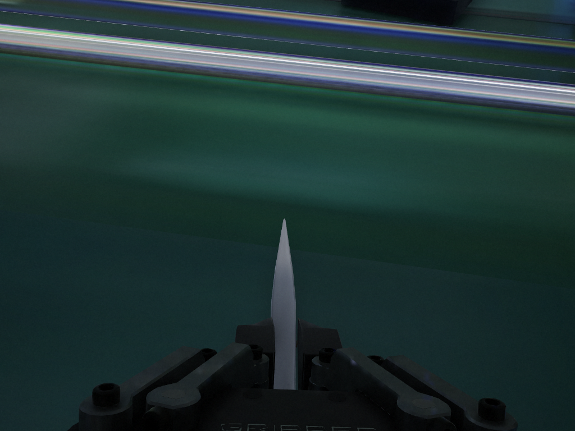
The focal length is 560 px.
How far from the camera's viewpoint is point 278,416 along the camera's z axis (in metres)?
0.123

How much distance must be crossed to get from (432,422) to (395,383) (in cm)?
1.7

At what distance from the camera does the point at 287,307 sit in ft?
0.759

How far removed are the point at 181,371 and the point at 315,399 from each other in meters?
0.033

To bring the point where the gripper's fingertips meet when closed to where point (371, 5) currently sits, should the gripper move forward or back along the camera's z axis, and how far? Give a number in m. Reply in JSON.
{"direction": "forward", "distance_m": 0.465}

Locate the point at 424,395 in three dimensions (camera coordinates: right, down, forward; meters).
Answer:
(0.030, 0.039, 0.122)

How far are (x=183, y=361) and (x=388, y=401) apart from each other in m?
0.049

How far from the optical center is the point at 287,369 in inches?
8.22

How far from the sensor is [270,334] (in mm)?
184

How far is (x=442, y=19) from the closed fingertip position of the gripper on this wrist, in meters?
0.550

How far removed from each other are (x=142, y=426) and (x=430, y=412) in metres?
0.057

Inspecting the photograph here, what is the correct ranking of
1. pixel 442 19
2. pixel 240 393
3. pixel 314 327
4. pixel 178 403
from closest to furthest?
1. pixel 178 403
2. pixel 240 393
3. pixel 314 327
4. pixel 442 19

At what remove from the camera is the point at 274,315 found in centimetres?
22.8

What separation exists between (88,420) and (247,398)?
3.7 cm

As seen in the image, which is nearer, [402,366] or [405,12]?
[402,366]

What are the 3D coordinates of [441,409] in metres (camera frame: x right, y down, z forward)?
(0.031, 0.040, 0.116)

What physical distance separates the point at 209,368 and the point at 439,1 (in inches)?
24.80

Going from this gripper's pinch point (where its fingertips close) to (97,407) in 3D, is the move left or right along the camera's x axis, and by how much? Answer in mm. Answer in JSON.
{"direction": "left", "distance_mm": 35}

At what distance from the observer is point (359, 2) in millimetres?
700

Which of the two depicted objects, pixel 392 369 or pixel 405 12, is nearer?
pixel 392 369

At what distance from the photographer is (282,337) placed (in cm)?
22.0

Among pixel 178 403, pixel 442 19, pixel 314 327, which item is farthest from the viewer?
pixel 442 19

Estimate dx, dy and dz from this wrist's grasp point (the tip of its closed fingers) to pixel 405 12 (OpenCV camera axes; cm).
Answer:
(14.5, -29.0, 45.2)

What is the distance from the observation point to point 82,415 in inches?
4.23

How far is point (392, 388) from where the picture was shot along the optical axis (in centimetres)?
12.5

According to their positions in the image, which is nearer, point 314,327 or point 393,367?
point 393,367

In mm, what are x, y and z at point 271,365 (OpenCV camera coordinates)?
(-5, 45, 167)
